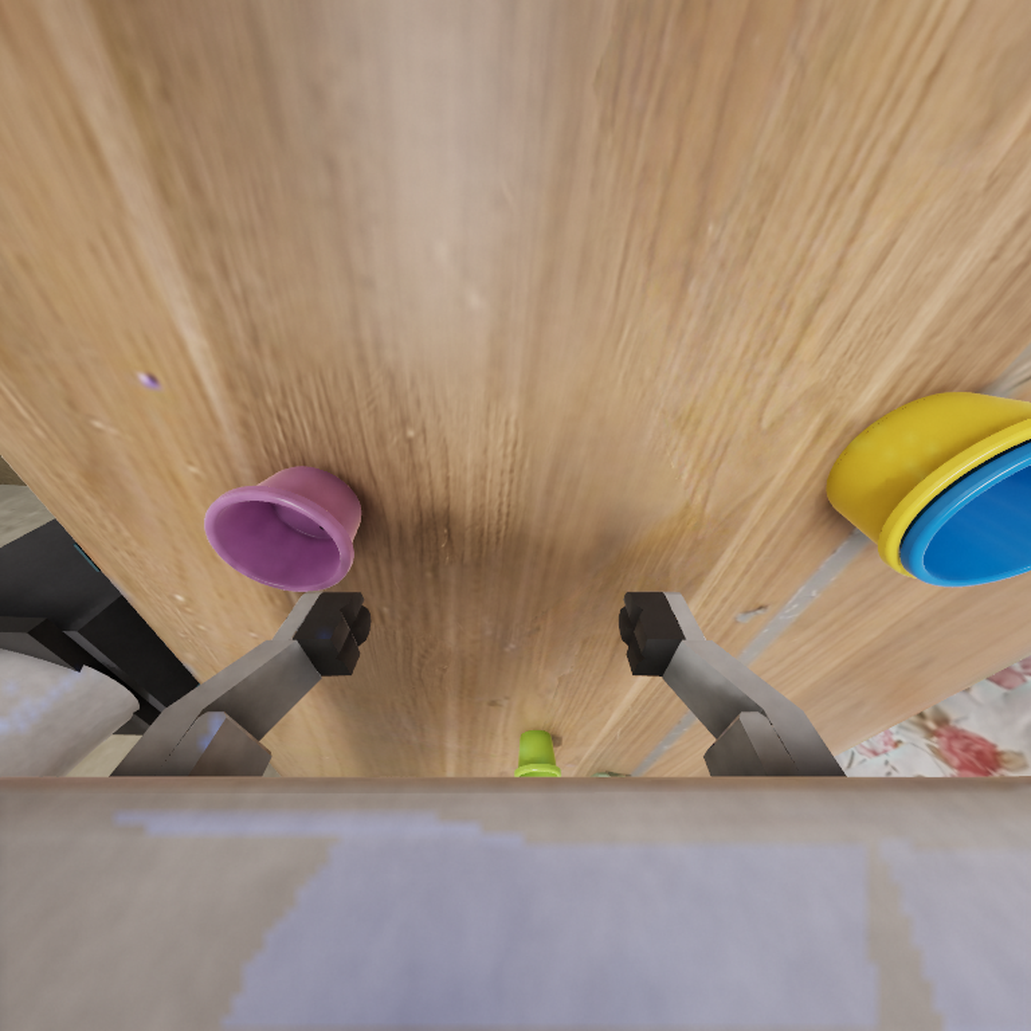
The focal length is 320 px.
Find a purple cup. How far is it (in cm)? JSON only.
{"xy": [277, 521], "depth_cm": 17.3}
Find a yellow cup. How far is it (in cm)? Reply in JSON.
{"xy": [893, 496], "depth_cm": 13.7}
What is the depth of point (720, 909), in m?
0.04
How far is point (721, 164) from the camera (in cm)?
10.2
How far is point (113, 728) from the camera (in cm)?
27.7
